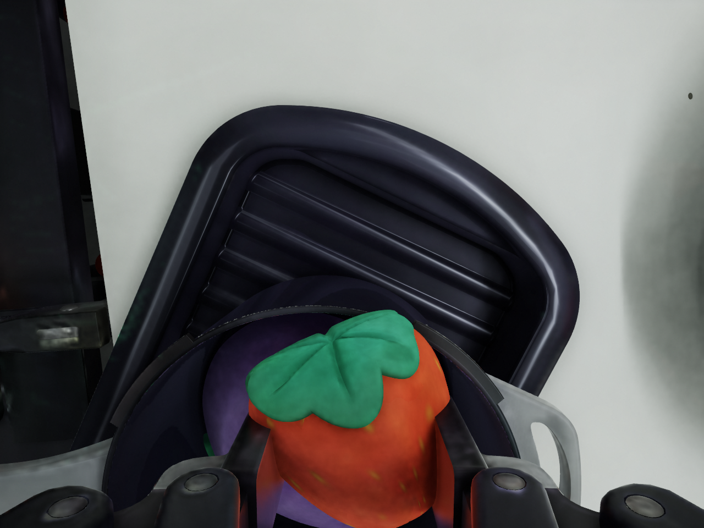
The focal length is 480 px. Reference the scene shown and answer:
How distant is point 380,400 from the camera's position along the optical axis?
0.316 ft

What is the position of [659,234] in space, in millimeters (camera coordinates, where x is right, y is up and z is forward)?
(131, 13, 205)

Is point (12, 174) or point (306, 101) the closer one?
point (306, 101)

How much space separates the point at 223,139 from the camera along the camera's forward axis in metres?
0.169

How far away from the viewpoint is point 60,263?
247mm

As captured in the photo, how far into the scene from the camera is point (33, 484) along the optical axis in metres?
0.134

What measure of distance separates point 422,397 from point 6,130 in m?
0.250

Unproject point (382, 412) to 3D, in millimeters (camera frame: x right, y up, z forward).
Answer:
(6, -30, 97)

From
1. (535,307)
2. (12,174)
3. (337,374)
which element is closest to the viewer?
(337,374)

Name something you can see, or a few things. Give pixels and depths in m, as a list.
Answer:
- red toy strawberry (369, 386): 0.097 m

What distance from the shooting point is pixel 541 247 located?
0.174 m

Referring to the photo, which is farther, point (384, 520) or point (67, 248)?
point (67, 248)

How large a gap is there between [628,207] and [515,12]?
9.4 cm

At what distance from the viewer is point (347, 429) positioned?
9.7 centimetres

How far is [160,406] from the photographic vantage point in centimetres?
15.3

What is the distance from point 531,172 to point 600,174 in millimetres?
30

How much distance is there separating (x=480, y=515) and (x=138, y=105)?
194mm

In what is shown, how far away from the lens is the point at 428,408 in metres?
0.105
